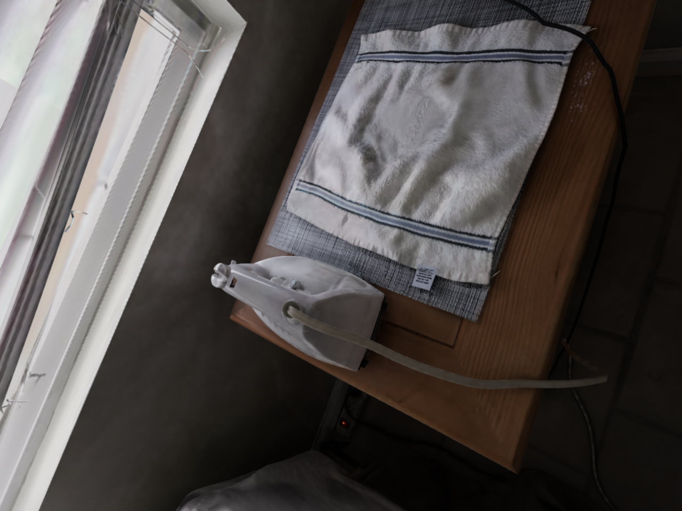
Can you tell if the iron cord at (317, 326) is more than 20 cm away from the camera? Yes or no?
yes
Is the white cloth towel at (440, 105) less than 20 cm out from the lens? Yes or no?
no
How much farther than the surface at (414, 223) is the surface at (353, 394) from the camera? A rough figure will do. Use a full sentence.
Depth-wise, the surface at (353, 394) exceeds the surface at (414, 223) by 59 cm.
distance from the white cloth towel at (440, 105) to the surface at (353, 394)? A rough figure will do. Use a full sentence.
As the crow flies, the white cloth towel at (440, 105) to the surface at (353, 394) is 82 cm.
